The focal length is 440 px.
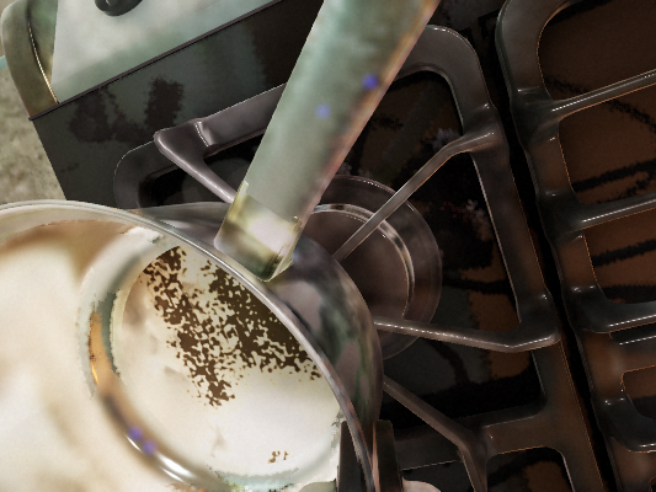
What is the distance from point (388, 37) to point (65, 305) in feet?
0.657

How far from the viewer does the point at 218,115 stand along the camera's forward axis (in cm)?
25.2

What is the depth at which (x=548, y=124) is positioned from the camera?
0.639 ft

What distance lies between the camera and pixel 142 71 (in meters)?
0.286

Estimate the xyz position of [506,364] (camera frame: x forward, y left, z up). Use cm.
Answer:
(26.6, -11.0, -7.3)

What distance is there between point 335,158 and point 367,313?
3.79 inches

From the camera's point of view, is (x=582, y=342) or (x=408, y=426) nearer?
(x=582, y=342)

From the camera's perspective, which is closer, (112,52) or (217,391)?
(217,391)

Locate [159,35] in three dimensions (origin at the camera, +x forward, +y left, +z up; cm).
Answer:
(27.7, 10.2, 12.9)

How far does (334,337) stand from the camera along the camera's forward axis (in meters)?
0.144

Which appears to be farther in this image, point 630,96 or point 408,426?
point 408,426

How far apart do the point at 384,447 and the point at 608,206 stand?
5.75 inches

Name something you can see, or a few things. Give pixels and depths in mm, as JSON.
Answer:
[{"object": "grate", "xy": [479, 123], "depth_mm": 212}]

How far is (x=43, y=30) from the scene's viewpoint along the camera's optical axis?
31.1cm

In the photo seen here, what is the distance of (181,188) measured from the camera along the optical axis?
0.296m

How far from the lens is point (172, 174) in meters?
0.296

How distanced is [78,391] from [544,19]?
11.54 inches

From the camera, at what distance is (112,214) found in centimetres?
12.1
